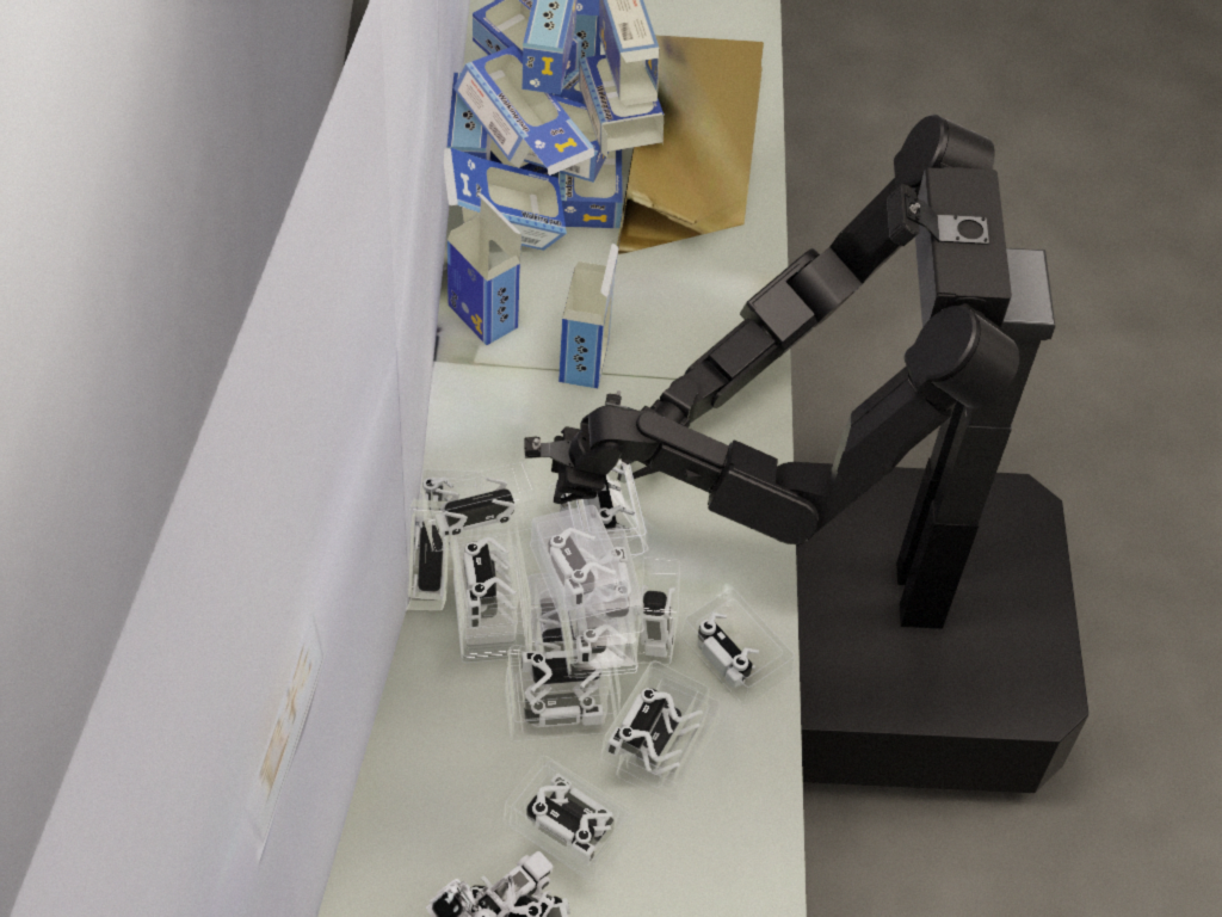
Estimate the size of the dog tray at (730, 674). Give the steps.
Actual span ≈ 17.0 cm
Edge pixels: (702, 606), (774, 687)
Span in the image = √((774 - 702)² + (687 - 606)²) = 108 px
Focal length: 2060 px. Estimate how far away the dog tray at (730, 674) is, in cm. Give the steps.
Distance from the camera = focal length · actual span / span in the image = 2060 · 17.0 / 108 = 324.3 cm
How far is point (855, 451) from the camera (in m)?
3.114
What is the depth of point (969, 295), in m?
3.050
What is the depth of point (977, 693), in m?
3.849
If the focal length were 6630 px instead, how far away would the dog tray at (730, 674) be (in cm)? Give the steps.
Distance from the camera = focal length · actual span / span in the image = 6630 · 17.0 / 108 = 1043.6 cm
